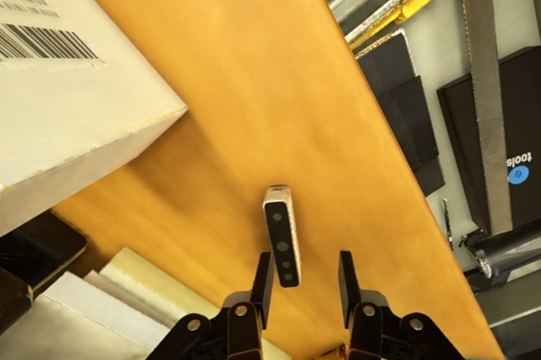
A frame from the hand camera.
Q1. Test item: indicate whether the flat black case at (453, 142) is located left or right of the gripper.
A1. right

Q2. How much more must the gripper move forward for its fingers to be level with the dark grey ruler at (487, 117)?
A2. 18.7 centimeters

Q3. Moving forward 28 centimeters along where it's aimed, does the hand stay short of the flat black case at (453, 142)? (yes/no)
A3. no

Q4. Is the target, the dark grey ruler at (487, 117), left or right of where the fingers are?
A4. right

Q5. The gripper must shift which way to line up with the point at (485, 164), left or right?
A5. right

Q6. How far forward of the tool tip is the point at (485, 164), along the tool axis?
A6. 18.1 centimeters

